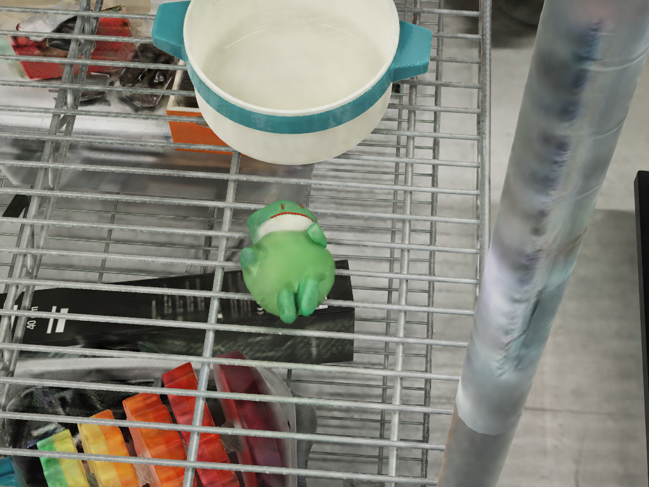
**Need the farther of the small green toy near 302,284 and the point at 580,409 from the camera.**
point at 580,409

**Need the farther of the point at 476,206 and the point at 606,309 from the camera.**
point at 606,309

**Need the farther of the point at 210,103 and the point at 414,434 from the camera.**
point at 414,434

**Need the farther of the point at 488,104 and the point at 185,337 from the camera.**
point at 185,337

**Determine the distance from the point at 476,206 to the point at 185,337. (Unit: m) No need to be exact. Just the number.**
0.55

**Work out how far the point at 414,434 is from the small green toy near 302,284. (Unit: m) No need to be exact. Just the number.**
0.80

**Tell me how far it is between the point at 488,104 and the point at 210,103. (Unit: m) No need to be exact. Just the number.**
0.17

